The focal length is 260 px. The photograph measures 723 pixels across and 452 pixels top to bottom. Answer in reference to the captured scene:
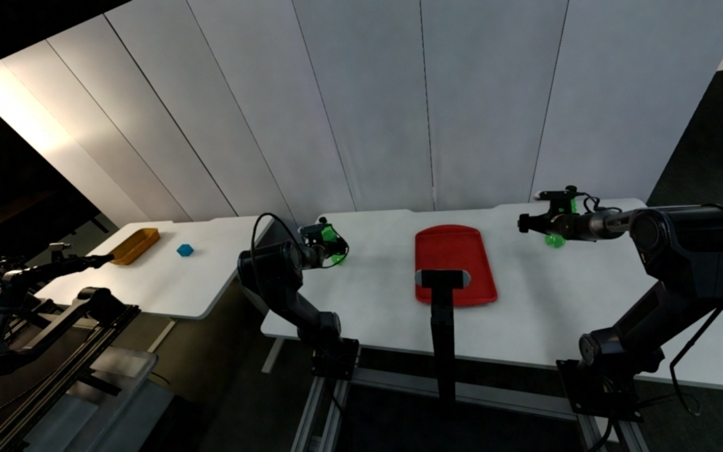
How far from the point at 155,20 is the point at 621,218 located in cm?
154.8

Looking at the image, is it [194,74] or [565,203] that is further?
[194,74]

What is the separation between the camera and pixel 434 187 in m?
1.20

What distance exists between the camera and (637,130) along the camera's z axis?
2.903 feet

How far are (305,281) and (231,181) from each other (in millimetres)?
777

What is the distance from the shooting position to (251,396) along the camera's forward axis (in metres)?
1.52

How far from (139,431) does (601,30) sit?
239.1 centimetres

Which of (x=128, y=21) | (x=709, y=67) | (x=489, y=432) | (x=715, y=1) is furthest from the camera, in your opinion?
(x=128, y=21)

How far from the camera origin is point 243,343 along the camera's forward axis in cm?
181.5

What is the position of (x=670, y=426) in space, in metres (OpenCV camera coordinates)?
(1.251, 0.812, 1.055)

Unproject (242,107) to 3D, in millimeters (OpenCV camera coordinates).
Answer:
(-526, -524, 1149)

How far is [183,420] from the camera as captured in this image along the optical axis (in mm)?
1377

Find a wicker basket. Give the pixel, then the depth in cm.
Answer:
(145, 242), 155.3 cm

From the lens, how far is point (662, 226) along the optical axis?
1.072ft

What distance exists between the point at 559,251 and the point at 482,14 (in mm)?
814

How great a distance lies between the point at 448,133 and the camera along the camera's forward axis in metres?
1.03

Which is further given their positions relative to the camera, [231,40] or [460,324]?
[231,40]

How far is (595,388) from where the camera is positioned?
1.685 ft
